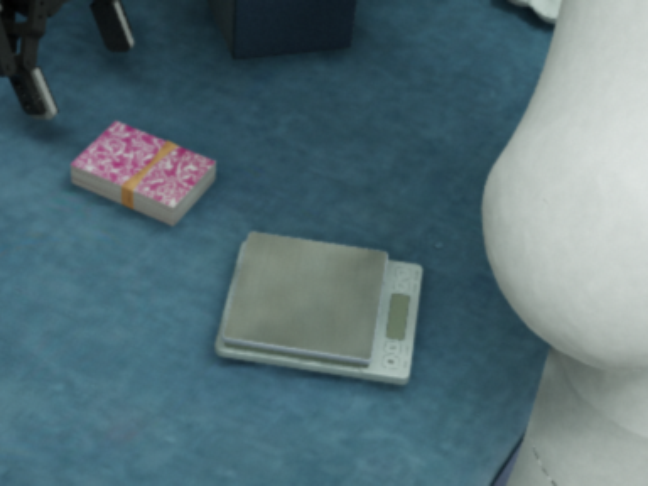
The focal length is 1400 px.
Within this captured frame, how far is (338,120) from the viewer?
1.090 meters

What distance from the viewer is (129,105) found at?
3.558ft

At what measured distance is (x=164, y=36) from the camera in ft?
3.783

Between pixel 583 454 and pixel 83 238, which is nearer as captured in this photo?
pixel 583 454

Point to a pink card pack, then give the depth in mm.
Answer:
(176,172), 1003 mm

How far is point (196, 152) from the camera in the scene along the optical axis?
1050 mm

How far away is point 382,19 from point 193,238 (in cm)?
31.5

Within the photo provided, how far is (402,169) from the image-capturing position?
105.4 centimetres

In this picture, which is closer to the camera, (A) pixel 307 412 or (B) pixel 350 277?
(A) pixel 307 412

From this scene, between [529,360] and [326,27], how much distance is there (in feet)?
1.165

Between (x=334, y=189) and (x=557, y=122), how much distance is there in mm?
544

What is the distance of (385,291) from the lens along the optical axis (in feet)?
3.102

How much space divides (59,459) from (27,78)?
25.8 cm

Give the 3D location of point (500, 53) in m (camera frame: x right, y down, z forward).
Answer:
(0.147, -0.158, 1.171)

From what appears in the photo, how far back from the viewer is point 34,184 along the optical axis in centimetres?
101.1

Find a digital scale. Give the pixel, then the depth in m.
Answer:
[334,301], 0.923 m

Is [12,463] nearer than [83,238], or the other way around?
[12,463]

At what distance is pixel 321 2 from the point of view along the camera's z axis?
111.8 centimetres

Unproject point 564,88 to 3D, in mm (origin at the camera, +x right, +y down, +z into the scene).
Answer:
(85, -55, 499)
